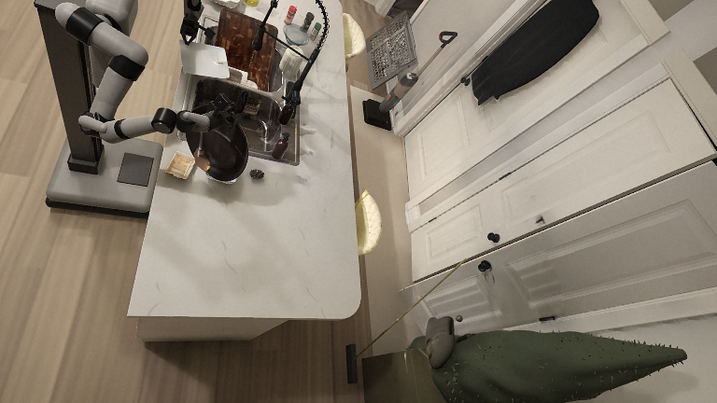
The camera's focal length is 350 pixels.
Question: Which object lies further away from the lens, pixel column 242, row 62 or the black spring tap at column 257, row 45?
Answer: Pixel column 242, row 62.

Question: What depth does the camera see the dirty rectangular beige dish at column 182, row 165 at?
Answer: 4.8ft.

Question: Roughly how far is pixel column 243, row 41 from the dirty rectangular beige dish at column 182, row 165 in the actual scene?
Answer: 2.9ft.

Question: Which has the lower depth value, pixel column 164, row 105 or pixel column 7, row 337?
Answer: Pixel column 7, row 337.

